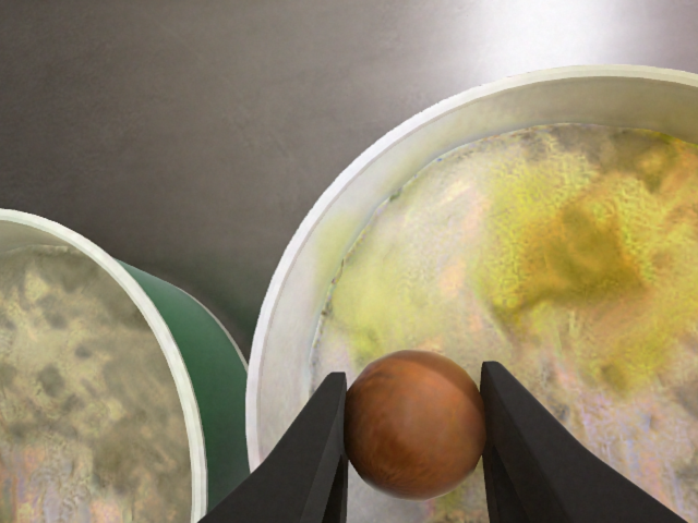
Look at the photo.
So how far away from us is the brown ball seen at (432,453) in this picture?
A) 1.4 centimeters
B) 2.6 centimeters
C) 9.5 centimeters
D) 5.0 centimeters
C) 9.5 centimeters
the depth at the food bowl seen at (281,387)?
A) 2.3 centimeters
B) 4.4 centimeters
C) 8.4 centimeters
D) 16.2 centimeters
D) 16.2 centimeters
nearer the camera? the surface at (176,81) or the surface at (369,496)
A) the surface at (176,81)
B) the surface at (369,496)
B) the surface at (369,496)
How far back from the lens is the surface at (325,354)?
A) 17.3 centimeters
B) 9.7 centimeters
A) 17.3 centimeters
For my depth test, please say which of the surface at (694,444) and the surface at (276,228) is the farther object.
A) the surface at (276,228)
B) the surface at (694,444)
A) the surface at (276,228)
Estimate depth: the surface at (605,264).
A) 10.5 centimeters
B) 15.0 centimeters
B) 15.0 centimeters
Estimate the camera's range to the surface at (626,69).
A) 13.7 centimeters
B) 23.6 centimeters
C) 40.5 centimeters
A) 13.7 centimeters
